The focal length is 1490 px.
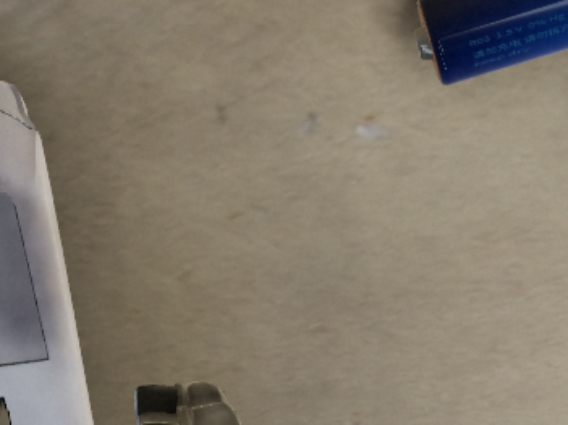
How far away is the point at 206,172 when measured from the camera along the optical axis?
0.603 feet

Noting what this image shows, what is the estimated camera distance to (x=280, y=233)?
7.67 inches

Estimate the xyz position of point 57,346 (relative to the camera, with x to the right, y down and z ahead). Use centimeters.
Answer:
(-2.5, 1.5, 16.1)

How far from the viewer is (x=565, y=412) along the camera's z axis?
0.784 ft

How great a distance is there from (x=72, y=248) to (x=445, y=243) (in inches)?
1.99

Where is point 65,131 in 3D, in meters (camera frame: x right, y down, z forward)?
(-0.026, -0.010, 0.175)

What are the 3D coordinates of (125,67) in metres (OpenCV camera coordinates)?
(-0.018, -0.017, 0.169)

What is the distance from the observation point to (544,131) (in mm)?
189

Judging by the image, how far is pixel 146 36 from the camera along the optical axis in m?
0.166

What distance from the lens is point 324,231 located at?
19.6 centimetres

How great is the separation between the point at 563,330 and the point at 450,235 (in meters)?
0.032

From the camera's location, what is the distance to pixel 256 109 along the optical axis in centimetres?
17.7

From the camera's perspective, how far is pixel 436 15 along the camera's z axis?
162mm

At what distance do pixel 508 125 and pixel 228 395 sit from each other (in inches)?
2.43

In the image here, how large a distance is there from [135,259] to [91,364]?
0.023 m

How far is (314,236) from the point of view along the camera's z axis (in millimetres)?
197
